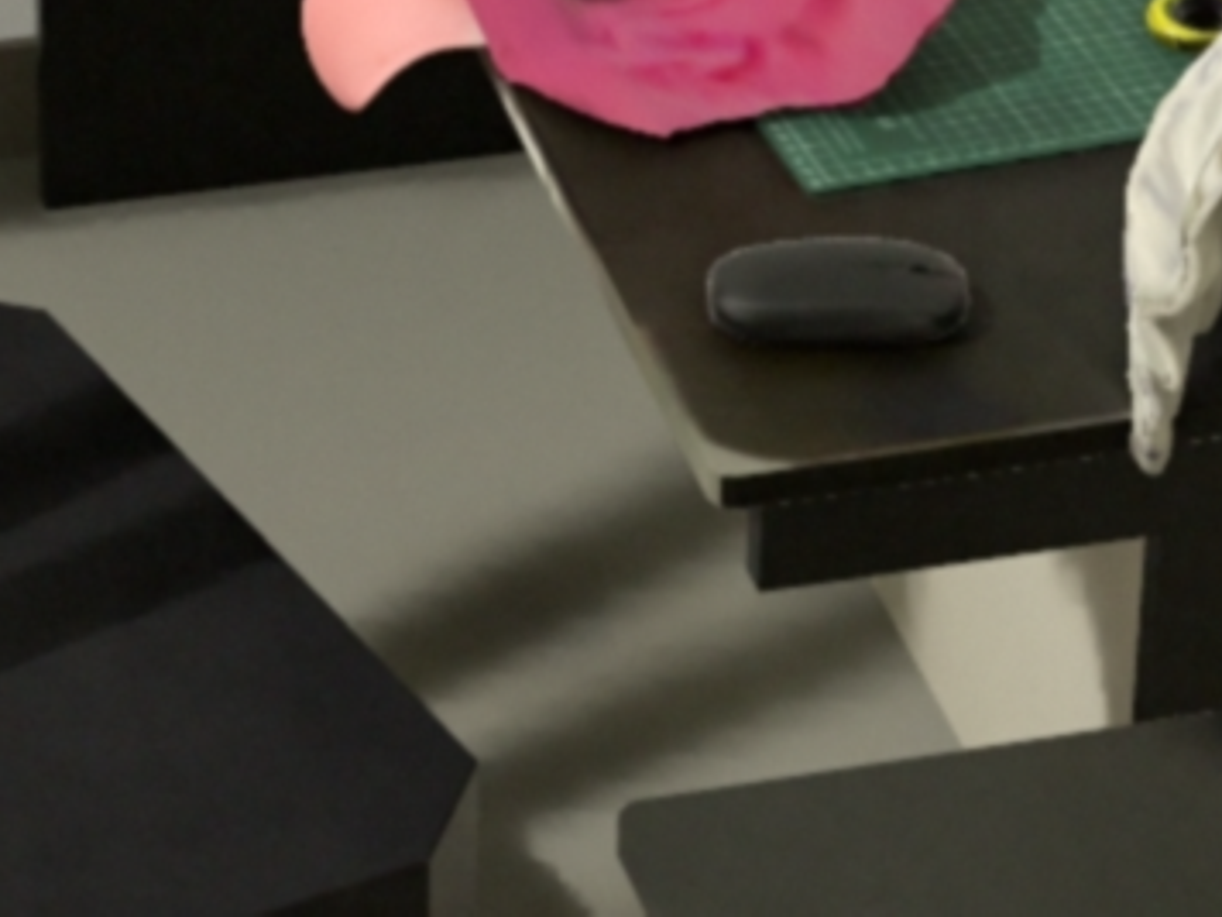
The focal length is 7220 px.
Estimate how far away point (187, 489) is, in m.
3.789
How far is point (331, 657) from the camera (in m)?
3.663
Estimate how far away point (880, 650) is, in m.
4.138
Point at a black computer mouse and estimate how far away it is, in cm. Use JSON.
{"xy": [901, 297], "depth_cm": 301.8}
